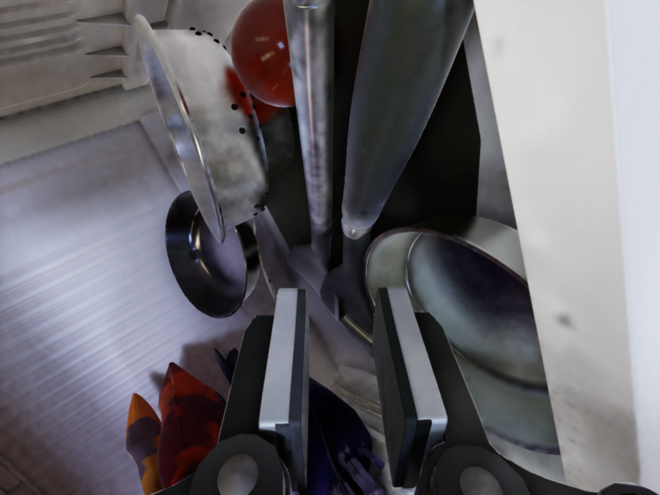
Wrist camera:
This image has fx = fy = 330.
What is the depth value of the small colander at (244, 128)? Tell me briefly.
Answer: It's about 13.0 cm away.
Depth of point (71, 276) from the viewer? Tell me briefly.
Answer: Approximately 24.2 cm.
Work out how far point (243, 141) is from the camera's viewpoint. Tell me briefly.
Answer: Close to 13.1 cm.
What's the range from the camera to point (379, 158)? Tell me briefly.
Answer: It's roughly 9.4 cm from the lens.
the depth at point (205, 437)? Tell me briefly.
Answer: Around 15.5 cm.
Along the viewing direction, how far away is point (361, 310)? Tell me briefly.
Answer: 19.4 cm from the camera.
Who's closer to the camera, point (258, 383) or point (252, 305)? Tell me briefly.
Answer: Point (258, 383) is closest.
